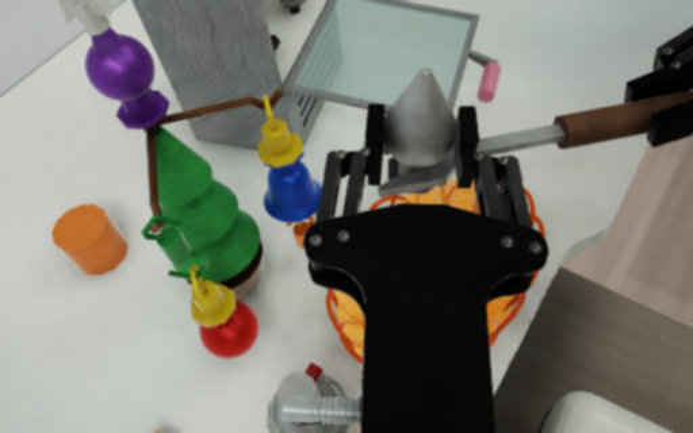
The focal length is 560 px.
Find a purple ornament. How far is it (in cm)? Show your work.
Pixel: (125, 60)
Endpoints: (98, 35), (156, 123)
Size in pixels = √((156 - 98)² + (123 - 35)²) = 105 px
Real size ≈ 5.1 cm
Depth = focal length · real size / size in pixels = 560 · 5.1 / 105 = 27.2 cm
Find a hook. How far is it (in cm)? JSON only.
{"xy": [175, 241], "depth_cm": 28.4}
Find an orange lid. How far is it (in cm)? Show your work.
Pixel: (91, 252)
Endpoints: (65, 213), (117, 265)
Size in pixels = √((117 - 65)² + (265 - 213)²) = 74 px
Real size ≈ 5.7 cm
Depth = focal length · real size / size in pixels = 560 · 5.7 / 74 = 43.1 cm
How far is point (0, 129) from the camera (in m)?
0.570
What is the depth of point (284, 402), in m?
0.189
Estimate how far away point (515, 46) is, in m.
0.564
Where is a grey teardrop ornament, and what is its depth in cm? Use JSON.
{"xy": [413, 111], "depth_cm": 22.9}
